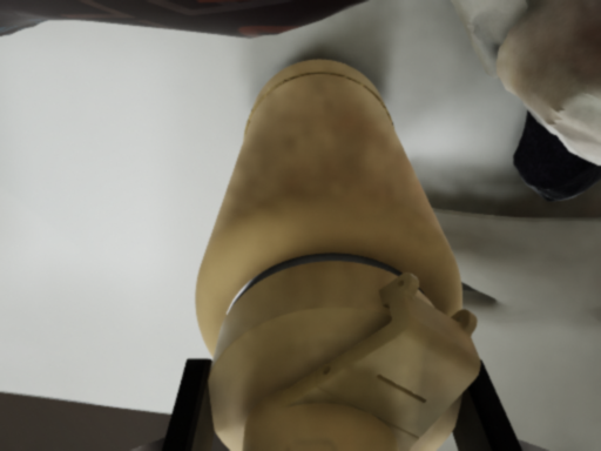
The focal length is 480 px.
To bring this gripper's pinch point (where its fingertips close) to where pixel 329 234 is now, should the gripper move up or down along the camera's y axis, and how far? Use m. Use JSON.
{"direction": "up", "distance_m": 0.039}

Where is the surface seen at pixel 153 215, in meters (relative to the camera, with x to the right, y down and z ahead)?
(-0.121, -0.008, 0.393)

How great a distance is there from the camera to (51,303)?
0.45m

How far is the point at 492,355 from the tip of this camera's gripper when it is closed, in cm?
26.2

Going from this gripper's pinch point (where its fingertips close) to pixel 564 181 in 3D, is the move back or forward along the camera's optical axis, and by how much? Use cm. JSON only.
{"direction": "forward", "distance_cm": 16.2}

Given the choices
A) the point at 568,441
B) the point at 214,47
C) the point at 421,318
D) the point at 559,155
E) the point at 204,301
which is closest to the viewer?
the point at 421,318

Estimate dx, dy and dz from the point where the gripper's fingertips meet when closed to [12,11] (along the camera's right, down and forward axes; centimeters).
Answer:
(-9.6, -10.6, 0.3)

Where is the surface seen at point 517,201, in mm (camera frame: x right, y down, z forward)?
(169, -19, 374)

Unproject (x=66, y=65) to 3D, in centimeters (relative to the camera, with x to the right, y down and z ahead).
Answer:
(-16.2, -11.1, 33.2)

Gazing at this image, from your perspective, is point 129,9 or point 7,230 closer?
point 129,9

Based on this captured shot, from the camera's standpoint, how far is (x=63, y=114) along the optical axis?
1.149 feet

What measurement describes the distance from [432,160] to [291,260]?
0.25m

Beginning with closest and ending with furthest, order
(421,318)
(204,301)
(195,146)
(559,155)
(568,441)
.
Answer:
(421,318)
(204,301)
(559,155)
(195,146)
(568,441)

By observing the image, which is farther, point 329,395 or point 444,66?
point 444,66

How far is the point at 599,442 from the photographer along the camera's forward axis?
1.246ft

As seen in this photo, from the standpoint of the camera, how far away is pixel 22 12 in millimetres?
146

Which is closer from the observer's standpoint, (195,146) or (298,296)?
(298,296)

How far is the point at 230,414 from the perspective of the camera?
128mm

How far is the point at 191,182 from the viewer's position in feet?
1.23

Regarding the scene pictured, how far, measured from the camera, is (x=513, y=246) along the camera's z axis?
328mm

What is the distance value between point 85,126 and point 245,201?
25.3 cm

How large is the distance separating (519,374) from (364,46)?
0.877 feet

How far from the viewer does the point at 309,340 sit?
0.376 feet

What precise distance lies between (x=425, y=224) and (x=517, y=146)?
0.802ft

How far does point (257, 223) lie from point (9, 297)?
403 millimetres

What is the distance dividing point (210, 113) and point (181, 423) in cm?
26.8

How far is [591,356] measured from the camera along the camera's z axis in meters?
0.34
